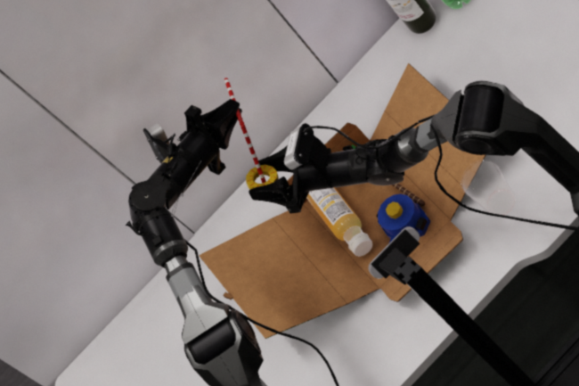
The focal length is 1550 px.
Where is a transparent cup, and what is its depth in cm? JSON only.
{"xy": [474, 184], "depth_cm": 267.2}
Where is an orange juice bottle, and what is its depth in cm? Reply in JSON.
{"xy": [346, 229], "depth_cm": 276.3}
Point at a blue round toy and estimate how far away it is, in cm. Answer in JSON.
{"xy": [402, 213], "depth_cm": 272.7}
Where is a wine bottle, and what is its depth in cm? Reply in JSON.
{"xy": [411, 4], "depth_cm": 287.7}
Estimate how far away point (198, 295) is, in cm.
233.1
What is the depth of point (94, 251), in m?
2.849
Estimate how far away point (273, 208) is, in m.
2.922
